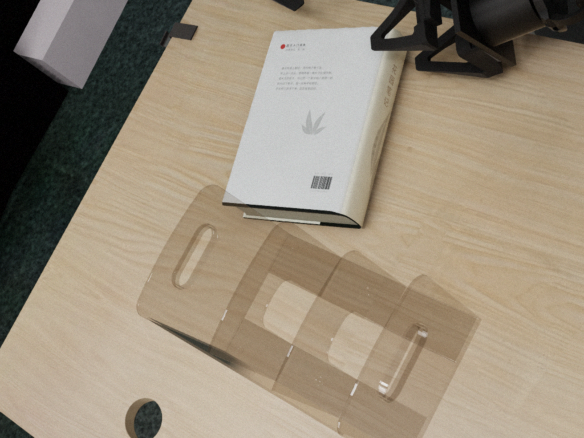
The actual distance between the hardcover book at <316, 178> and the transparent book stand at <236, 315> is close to 18.2 centimeters.
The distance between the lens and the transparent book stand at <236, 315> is 78.7 centimeters.
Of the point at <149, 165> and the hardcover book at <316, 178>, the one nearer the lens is the hardcover book at <316, 178>.
